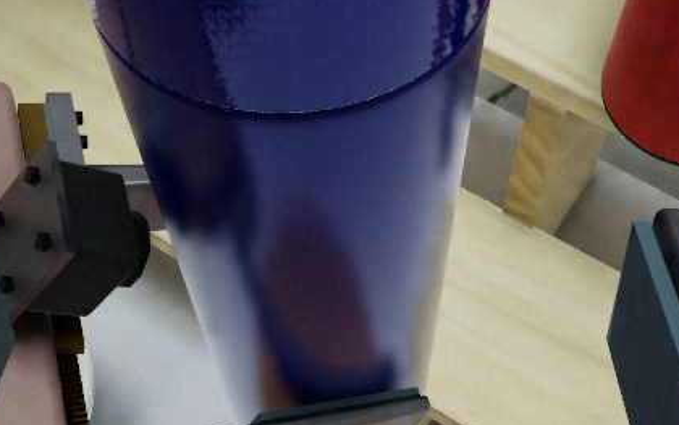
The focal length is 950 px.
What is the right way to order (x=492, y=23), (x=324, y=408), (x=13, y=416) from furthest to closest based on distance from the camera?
(x=492, y=23) → (x=324, y=408) → (x=13, y=416)

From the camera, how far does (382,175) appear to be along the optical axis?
0.152 metres

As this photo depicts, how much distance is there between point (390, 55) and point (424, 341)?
0.399 ft

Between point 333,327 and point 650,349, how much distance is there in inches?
3.80

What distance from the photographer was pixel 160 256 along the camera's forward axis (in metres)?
0.509

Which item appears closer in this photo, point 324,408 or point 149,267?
point 324,408

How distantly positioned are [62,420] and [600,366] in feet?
0.853

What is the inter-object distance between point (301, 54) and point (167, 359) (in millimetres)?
377

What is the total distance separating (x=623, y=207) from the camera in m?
0.519

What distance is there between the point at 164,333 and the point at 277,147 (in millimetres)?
362

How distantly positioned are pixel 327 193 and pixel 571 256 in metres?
0.293

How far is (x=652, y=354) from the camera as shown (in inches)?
4.13

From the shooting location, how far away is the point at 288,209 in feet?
0.506

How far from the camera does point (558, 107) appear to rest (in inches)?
14.08

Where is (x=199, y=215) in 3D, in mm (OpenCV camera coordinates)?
(-24, 1, 166)

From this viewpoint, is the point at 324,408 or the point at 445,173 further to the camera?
the point at 324,408

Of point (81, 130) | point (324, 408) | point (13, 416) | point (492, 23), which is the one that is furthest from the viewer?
point (81, 130)

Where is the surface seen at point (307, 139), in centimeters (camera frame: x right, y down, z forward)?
(-0.5, -1.0, 13.8)

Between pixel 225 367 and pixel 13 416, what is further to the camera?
pixel 225 367

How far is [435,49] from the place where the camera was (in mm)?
133

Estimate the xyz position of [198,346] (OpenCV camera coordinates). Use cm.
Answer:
(-7.1, 6.8, 48.1)

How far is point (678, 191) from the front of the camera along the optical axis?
555mm

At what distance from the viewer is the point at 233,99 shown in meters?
0.131
